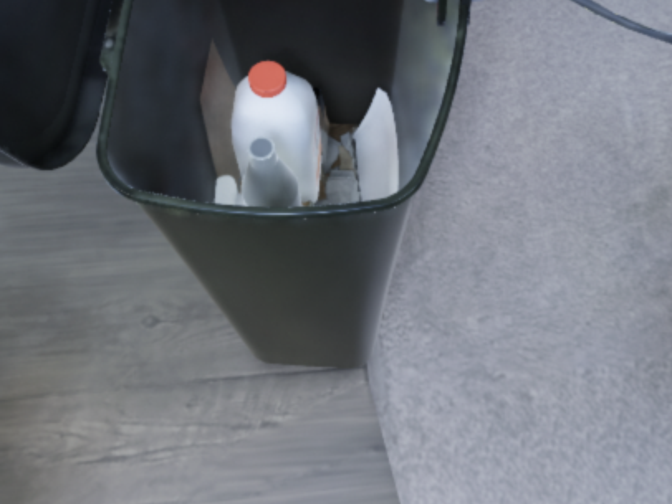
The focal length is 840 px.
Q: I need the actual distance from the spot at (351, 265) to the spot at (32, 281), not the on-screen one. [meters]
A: 0.62 m
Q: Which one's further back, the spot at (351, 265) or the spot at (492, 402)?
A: the spot at (492, 402)
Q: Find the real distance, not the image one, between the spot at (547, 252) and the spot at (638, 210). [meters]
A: 0.16 m
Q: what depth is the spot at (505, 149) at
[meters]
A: 1.28 m
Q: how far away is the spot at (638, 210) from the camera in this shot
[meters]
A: 1.25 m
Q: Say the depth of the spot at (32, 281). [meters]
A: 1.17 m
